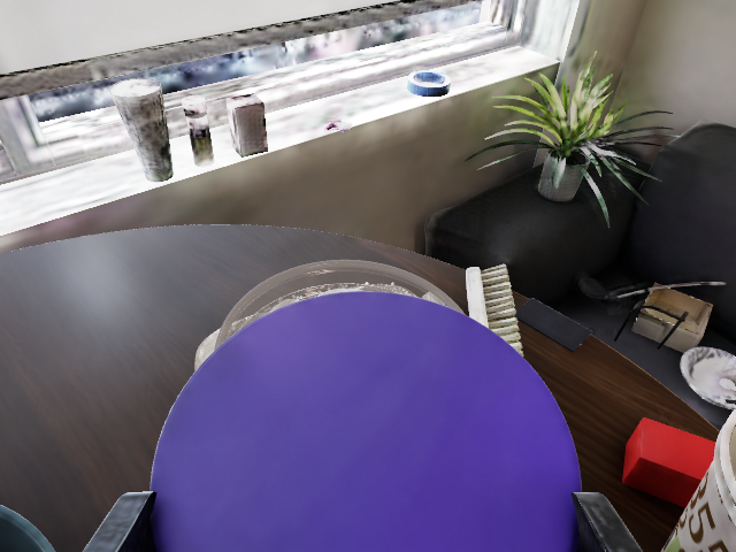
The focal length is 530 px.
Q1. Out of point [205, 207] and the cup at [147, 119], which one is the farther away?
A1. Point [205, 207].

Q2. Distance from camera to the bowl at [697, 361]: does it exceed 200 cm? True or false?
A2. False.

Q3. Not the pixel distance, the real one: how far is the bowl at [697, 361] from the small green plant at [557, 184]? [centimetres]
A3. 50.2 cm.

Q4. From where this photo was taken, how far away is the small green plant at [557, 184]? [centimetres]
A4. 114.7 cm.

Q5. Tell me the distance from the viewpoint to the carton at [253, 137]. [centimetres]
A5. 93.7 cm.

